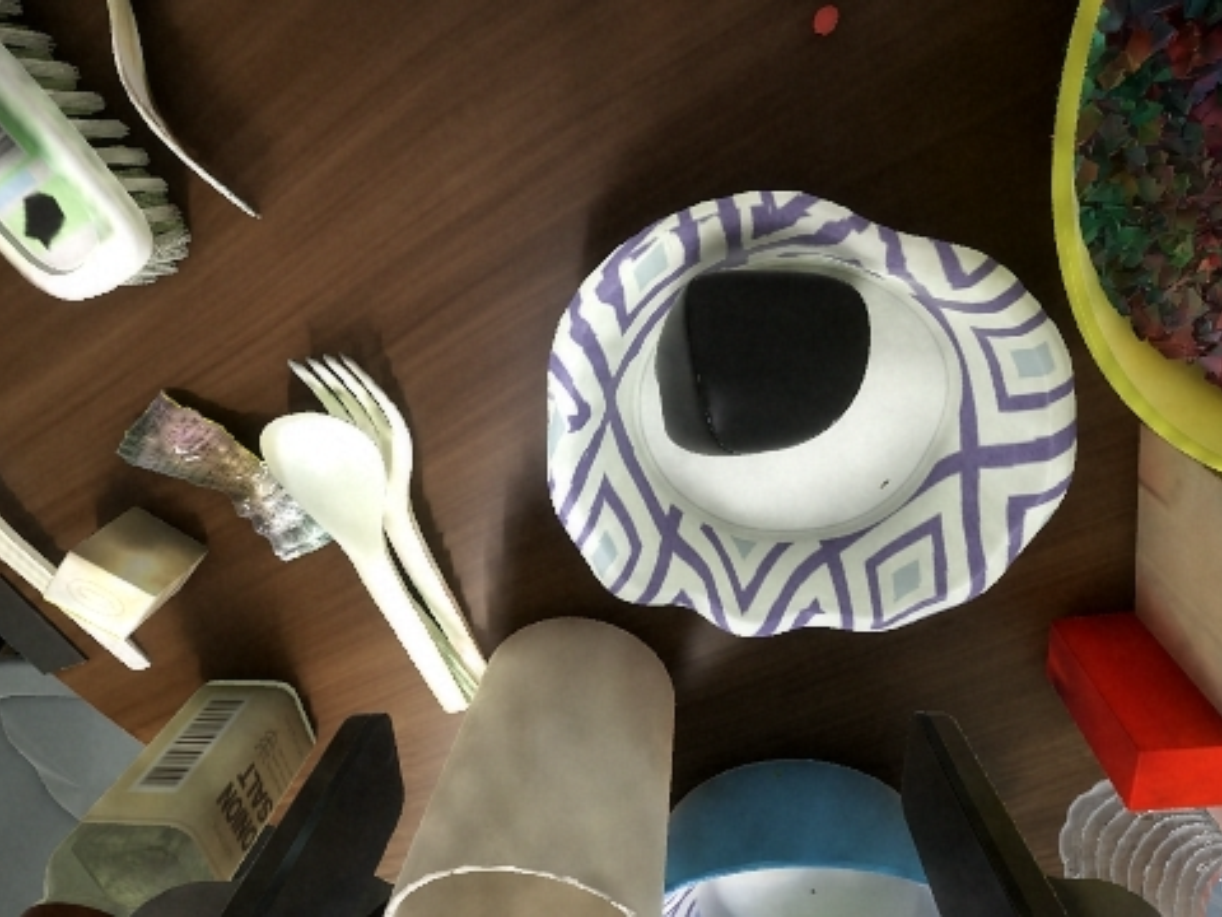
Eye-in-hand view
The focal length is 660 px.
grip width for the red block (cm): 3.9
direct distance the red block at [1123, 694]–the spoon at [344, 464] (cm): 27.3
